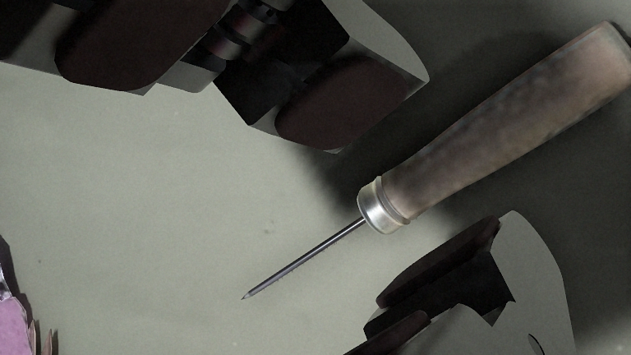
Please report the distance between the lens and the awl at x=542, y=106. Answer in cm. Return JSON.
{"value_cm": 16.5}
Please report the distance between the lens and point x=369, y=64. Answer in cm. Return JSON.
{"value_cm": 14.6}
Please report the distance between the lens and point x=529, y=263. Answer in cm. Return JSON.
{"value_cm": 14.2}
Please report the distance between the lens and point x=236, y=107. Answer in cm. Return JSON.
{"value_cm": 15.2}
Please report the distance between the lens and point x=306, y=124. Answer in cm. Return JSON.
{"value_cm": 15.7}
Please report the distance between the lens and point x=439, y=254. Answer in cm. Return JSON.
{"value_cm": 14.4}
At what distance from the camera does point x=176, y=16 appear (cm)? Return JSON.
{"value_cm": 10.8}
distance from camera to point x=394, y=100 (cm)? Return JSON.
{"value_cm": 16.5}
